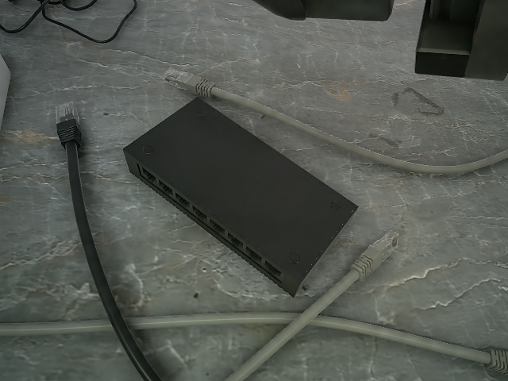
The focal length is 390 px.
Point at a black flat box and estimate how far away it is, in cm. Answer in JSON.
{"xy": [286, 222], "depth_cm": 23.8}
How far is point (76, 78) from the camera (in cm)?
30.5
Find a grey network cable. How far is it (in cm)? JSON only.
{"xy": [187, 85], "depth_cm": 31.1}
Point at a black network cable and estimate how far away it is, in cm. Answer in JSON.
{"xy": [67, 125], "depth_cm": 26.5}
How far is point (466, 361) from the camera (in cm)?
23.8
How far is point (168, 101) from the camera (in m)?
0.309
